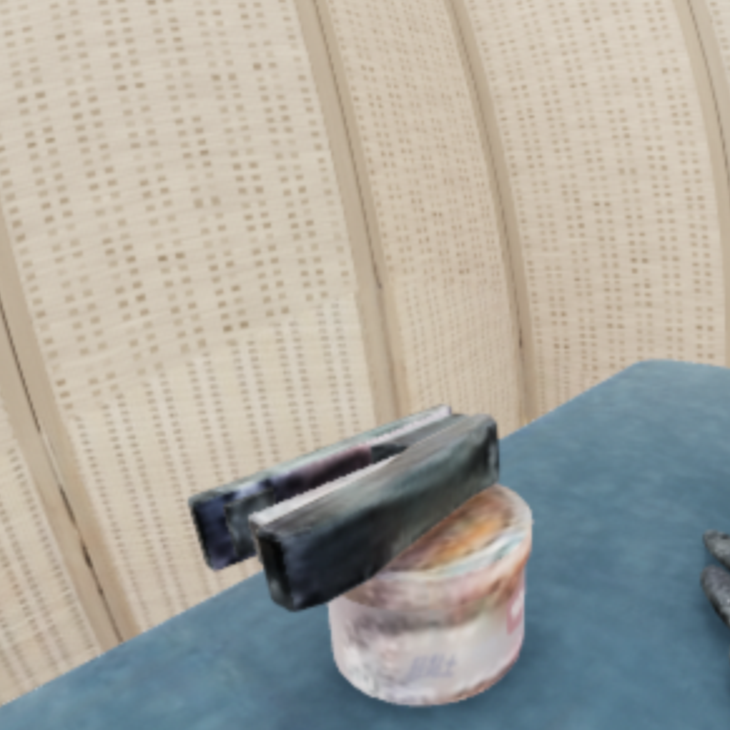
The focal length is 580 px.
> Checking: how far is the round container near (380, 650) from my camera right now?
About 189 mm
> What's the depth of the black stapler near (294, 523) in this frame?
About 165 mm
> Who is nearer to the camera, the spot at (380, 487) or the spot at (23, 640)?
The spot at (380, 487)
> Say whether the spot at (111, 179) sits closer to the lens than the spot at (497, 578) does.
No
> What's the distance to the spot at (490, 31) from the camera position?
About 1076 mm
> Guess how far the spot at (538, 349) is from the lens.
About 1235 mm
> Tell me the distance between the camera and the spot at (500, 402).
About 1189 mm
